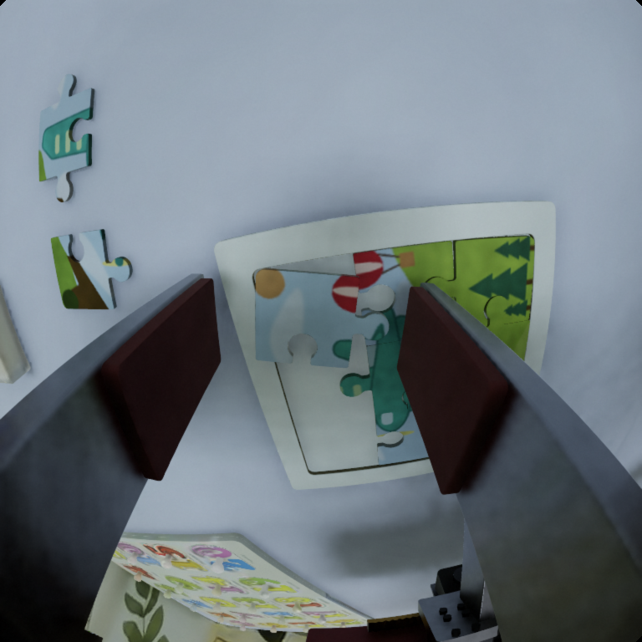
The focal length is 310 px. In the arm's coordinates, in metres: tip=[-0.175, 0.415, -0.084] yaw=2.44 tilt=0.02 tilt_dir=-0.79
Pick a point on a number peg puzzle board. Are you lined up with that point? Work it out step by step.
Number peg puzzle board: pixel (288, 578)
Where the gripper would land: (311, 309)
Gap right in the picture ≈ -0.010 m
Gap up in the picture ≈ -0.209 m
Picture right, in the arm's axes = (cos(yaw), sin(yaw)) = (cos(2.44), sin(2.44)) = (-0.764, 0.645)
Picture up, in the arm's axes = (-sin(yaw), cos(yaw)) = (-0.645, -0.764)
Move = gap right * picture right + gap up * picture up = -0.010 * (-0.764, 0.645) + (-0.209) * (-0.645, -0.764) = (0.142, 0.153) m
New position = tip + move = (-0.175, 0.415) + (0.142, 0.153) = (-0.033, 0.568) m
Length of the move = sqrt(0.142^2 + 0.153^2) = 0.209 m
Lined up (within 0.02 m)? 0.209 >= 0.02, so no
